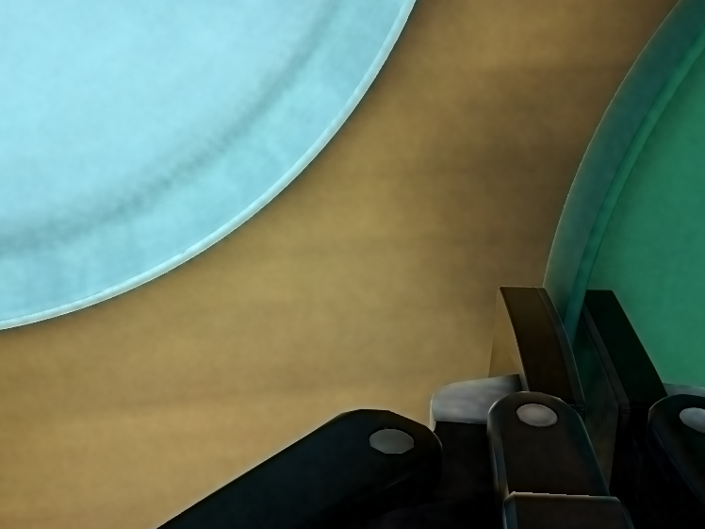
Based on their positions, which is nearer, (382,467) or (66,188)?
(382,467)

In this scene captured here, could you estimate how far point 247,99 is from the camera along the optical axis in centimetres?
20.4

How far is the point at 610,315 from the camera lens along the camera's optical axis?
15.8 cm

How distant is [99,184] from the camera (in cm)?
20.3

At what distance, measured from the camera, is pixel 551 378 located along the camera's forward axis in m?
0.14

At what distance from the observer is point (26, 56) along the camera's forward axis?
190 millimetres

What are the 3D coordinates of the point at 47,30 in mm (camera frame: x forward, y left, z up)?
(190, 54, 41)

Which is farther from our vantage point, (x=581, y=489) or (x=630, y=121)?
(x=630, y=121)

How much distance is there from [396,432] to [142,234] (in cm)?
9.3

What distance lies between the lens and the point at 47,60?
19.2cm

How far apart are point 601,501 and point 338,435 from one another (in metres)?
0.03

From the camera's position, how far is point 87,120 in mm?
198

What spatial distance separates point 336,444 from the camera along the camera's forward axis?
0.12 m

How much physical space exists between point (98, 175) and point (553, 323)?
9.4cm

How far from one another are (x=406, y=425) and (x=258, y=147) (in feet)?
0.30

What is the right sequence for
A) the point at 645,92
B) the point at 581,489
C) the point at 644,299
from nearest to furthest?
the point at 581,489
the point at 645,92
the point at 644,299

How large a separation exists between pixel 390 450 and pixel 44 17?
0.11m

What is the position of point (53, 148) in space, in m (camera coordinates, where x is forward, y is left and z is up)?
(0.198, 0.055, 0.021)

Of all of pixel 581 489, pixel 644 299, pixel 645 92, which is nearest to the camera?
pixel 581 489

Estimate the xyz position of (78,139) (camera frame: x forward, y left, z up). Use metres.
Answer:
(0.199, 0.051, 0.023)

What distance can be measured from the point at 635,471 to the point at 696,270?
0.215 ft

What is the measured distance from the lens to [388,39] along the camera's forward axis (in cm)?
18.6

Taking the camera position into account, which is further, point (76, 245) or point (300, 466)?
point (76, 245)
